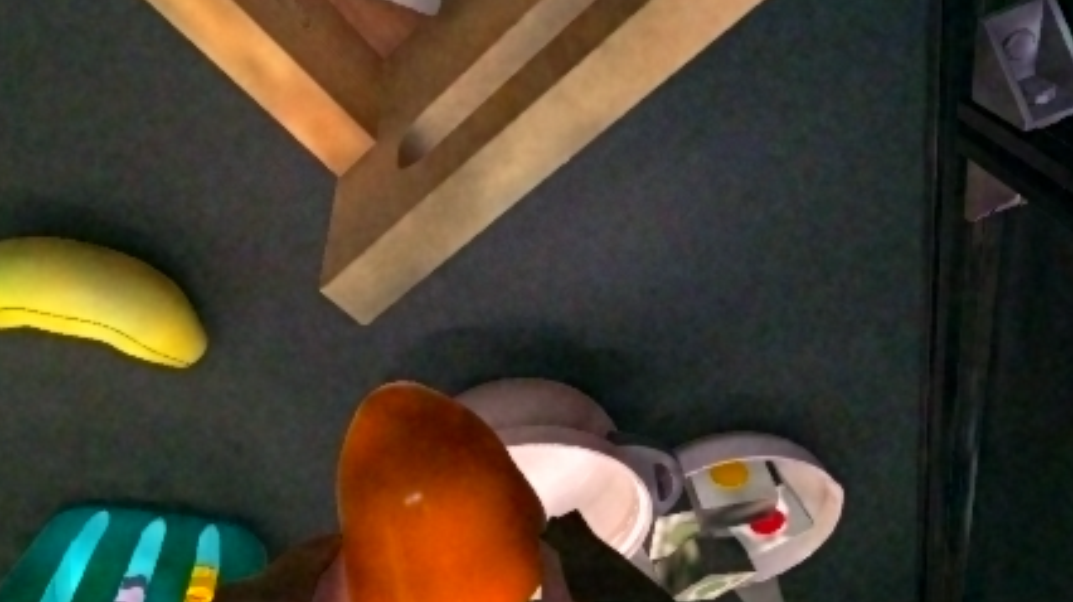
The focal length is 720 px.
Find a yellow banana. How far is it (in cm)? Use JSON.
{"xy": [66, 273], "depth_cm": 26.2}
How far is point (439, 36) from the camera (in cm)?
20.2
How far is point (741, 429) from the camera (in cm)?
37.8
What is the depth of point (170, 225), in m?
0.284
